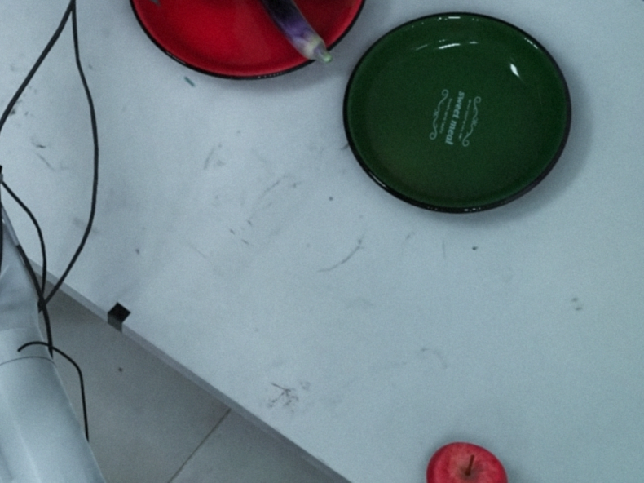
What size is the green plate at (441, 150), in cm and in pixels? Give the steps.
Actual size ~ 22.4 cm
Opposite edges: (342, 112), (571, 112)
Size in pixels = 571 - 342 = 229 px
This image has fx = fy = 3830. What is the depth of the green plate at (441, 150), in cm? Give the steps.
Depth = focal length * actual size / size in pixels = 3830 * 22.4 / 229 = 374.6 cm
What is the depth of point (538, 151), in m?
3.769
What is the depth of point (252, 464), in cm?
422.2
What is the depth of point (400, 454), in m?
3.630
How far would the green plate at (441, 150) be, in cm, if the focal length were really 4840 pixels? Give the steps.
Depth = focal length * actual size / size in pixels = 4840 * 22.4 / 229 = 473.4 cm
